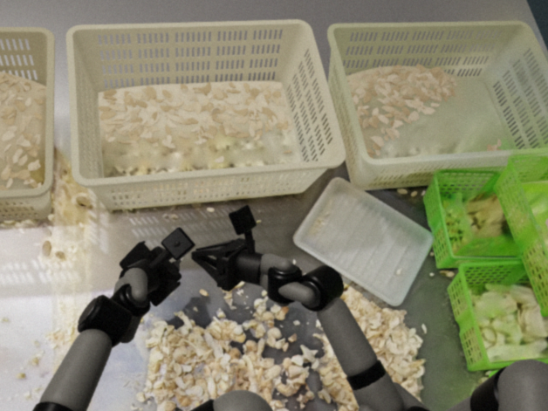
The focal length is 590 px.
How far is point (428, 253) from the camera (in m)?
1.32
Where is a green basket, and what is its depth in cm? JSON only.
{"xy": [530, 232], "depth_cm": 119.0}
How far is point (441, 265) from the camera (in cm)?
128.7
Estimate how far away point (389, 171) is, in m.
1.26
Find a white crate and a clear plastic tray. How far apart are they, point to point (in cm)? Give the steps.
White crate: pixel (291, 52), depth ≈ 137.3 cm
Clear plastic tray: pixel (366, 245), depth ≈ 130.4 cm
Gap across the image ≈ 47.5 cm
Depth gap = 137.3 - 130.4 = 6.9 cm
Straight-line distance = sqrt(gap across the image^2 + depth gap^2) = sqrt(47.5^2 + 6.9^2) = 48.0 cm
